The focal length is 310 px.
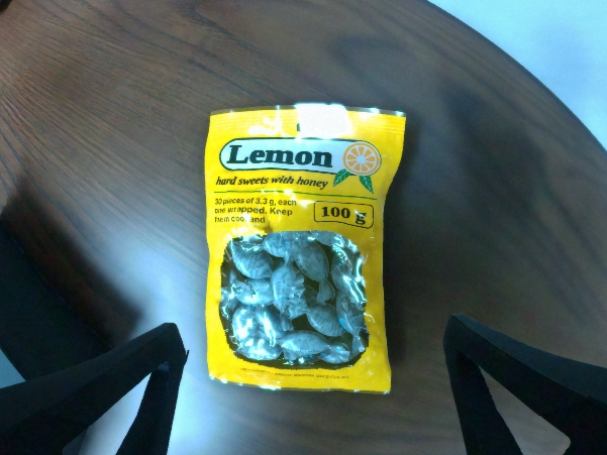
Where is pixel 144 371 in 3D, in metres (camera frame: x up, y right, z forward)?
(-0.038, -0.042, 0.069)

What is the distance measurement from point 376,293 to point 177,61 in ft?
0.68

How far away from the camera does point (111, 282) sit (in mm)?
184

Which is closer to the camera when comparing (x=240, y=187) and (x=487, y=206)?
(x=240, y=187)

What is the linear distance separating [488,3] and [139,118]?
32.5 cm

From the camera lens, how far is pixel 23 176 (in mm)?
188

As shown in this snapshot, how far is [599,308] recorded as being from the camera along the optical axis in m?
0.18

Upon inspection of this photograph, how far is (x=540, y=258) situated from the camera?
183 millimetres

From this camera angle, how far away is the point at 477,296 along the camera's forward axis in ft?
0.60

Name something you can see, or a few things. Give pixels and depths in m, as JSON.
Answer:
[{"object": "yellow candy bag", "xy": [325, 221], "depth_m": 0.153}]

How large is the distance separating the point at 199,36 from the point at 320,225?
170 millimetres

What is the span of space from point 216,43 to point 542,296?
1.011ft

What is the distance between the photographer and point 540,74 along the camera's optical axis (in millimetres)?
235

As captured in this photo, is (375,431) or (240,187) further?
(375,431)

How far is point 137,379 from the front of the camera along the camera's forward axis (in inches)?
2.55

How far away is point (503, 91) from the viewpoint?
18.8 cm

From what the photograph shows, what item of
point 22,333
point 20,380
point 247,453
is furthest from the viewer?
point 247,453

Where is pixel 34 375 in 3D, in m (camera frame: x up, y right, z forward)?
(-0.081, -0.148, 0.109)
